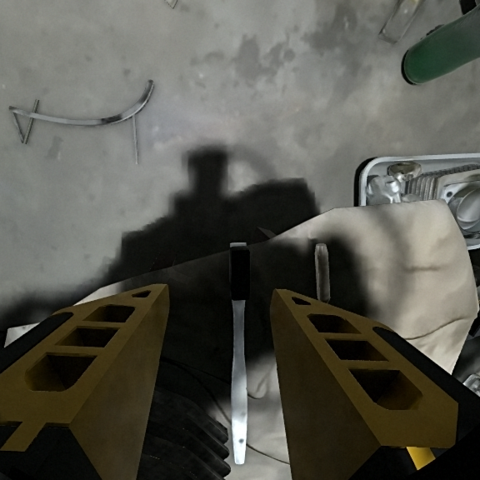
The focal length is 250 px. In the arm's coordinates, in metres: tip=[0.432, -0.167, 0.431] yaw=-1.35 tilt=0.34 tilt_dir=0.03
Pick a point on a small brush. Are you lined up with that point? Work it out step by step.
Small brush: at (241, 266)
Going straight down, the gripper lands at: (206, 203)
Gap right in the image ~ 0.014 m
Gap up in the image ~ 0.001 m
Image right, in the arm's axes = (cos(yaw), sin(yaw)) = (cos(-1.35), sin(-1.35)) = (0.219, -0.976)
Image up, in the arm's axes = (-sin(yaw), cos(yaw)) = (0.976, 0.219)
Move = gap right * image right + gap up * image up = 0.014 * (0.219, -0.976) + 0.001 * (0.976, 0.219) = (0.004, -0.013) m
Goal = tip + move = (0.432, -0.167) + (0.004, -0.013) = (0.436, -0.180) m
Distance to move = sqrt(0.004**2 + (-0.013)**2) = 0.014 m
Lined up (within 0.02 m)? 0.014 < 0.02, so yes
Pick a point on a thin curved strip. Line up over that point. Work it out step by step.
Thin curved strip: at (136, 107)
Going straight down, the gripper lands at: (206, 203)
Gap right in the image ~ -0.117 m
Gap up in the image ~ 0.152 m
Image right, in the arm's axes = (cos(yaw), sin(yaw)) = (cos(-1.35), sin(-1.35)) = (0.219, -0.976)
Image up, in the arm's axes = (-sin(yaw), cos(yaw)) = (0.976, 0.219)
Move = gap right * image right + gap up * image up = -0.117 * (0.219, -0.976) + 0.152 * (0.976, 0.219) = (0.123, 0.147) m
Goal = tip + move = (0.432, -0.167) + (0.123, 0.147) = (0.555, -0.020) m
Distance to move = sqrt(0.123**2 + 0.147**2) = 0.192 m
Lined up before the move (within 0.02 m)? 0.192 >= 0.02, so no
